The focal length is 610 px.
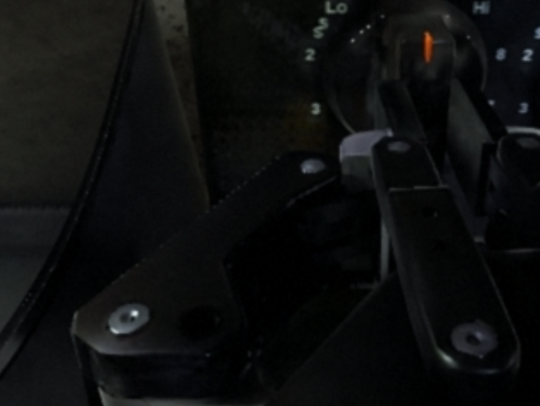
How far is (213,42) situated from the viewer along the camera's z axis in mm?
194

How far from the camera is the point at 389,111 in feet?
0.47

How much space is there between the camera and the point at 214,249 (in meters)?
0.10

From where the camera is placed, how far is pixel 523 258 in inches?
3.74

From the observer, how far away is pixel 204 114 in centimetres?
20.9

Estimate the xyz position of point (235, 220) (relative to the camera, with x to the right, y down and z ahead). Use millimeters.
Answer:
(-4, 2, 106)

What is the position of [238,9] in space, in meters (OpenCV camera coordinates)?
(-0.008, -0.062, 0.187)

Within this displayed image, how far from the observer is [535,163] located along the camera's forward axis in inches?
4.41

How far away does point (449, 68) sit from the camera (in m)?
0.15

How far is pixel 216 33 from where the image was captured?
192 millimetres

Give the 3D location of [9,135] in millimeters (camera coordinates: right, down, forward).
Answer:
(-62, -18, 158)

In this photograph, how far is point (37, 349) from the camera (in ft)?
0.44
